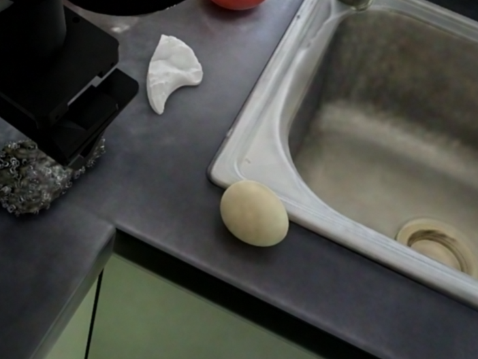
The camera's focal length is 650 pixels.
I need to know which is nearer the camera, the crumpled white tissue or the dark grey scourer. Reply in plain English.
Of the crumpled white tissue and the dark grey scourer, the camera is closer to the dark grey scourer.
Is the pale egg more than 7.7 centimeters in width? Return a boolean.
False
